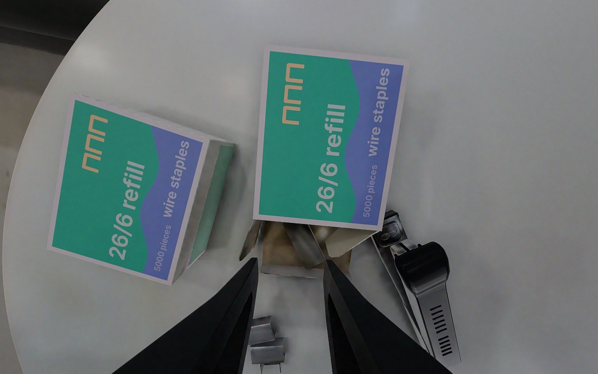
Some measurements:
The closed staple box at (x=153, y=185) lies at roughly 81 mm from the camera.
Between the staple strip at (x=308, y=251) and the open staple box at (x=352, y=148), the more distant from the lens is the staple strip.
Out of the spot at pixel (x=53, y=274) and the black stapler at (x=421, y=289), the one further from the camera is the spot at pixel (x=53, y=274).
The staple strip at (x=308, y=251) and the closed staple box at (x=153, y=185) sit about 80 mm from each other.
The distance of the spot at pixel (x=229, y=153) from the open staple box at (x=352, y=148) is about 62 mm.
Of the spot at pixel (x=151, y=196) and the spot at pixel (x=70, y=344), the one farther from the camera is the spot at pixel (x=70, y=344).
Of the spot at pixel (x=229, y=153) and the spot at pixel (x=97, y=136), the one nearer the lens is the spot at pixel (x=97, y=136).
